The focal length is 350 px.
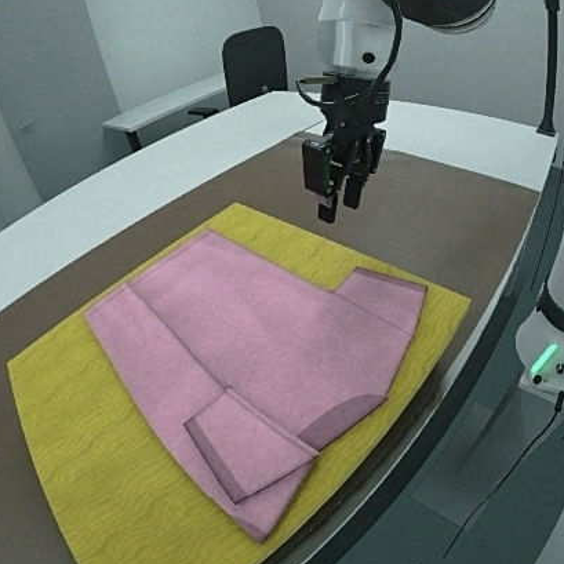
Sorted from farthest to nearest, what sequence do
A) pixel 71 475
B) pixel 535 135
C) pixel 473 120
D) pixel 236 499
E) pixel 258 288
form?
pixel 473 120 → pixel 535 135 → pixel 258 288 → pixel 71 475 → pixel 236 499

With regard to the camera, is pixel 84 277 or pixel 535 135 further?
pixel 535 135

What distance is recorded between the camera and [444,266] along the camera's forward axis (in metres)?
0.555

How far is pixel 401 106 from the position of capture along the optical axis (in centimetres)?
117.8

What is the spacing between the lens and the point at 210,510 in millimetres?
261

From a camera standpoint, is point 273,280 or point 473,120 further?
point 473,120

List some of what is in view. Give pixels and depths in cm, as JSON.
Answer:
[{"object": "board", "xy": [173, 541], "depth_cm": 24.1}]

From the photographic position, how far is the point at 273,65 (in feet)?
5.927

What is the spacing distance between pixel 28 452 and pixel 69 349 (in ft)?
0.702

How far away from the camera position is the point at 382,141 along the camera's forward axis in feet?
1.307

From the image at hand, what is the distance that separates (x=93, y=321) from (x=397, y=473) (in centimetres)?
98.8

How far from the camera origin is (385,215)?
0.691m

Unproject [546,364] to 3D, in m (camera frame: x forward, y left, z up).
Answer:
(0.444, -0.423, -0.147)

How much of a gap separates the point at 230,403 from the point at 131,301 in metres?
0.234

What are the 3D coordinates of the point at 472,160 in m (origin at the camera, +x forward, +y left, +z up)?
(0.795, -0.509, 0.308)

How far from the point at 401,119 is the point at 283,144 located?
1.427 feet

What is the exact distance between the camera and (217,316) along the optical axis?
426 mm

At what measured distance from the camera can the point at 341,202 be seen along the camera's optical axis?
0.758 m
